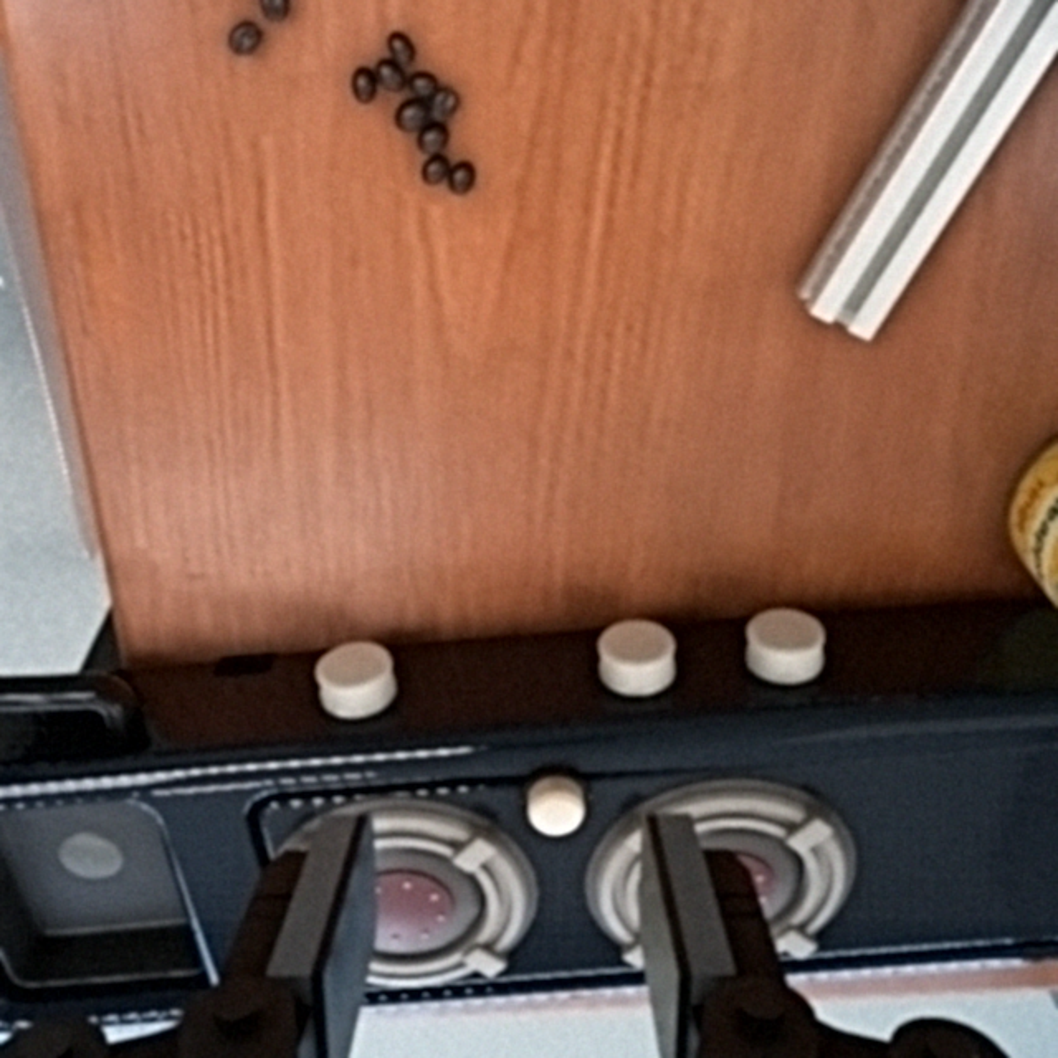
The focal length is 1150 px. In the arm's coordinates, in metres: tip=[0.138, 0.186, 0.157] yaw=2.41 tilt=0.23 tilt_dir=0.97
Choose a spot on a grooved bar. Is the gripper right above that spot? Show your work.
Grooved bar: pixel (991, 93)
Spot straight below the gripper: (495, 319)
Offset right in the picture ~ 0.135 m
Offset up in the picture ~ 0.069 m
Picture right, in the arm's axes = (cos(yaw), sin(yaw)) = (cos(2.41), sin(2.41)) = (-0.744, 0.668)
Picture up, in the arm's axes = (-sin(yaw), cos(yaw)) = (-0.668, -0.744)
Move = offset right * picture right + offset up * picture up = 0.135 * (-0.744, 0.668) + 0.069 * (-0.668, -0.744) = (-0.147, 0.039) m
Goal = tip + move = (0.138, 0.186) + (-0.147, 0.039) = (-0.009, 0.225) m
Length of the move = sqrt((-0.147)**2 + 0.039**2) = 0.152 m
Lined up (within 0.02 m)? 0.152 >= 0.02, so no
